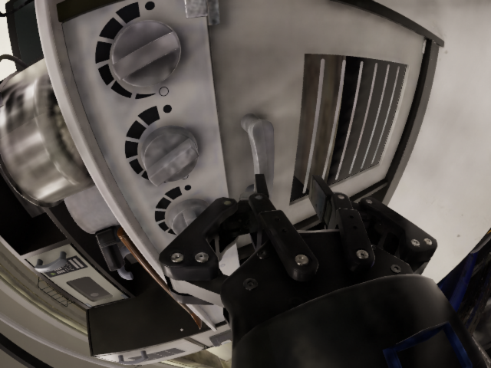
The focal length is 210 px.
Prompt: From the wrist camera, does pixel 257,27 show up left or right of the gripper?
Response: Left

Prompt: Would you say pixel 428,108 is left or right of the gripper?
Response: Right

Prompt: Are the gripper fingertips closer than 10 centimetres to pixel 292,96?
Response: Yep

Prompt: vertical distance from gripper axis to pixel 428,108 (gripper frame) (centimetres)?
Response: Up: 8.5 centimetres

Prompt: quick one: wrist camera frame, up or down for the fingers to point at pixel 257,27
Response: Up

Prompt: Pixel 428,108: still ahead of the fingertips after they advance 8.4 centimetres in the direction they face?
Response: Yep

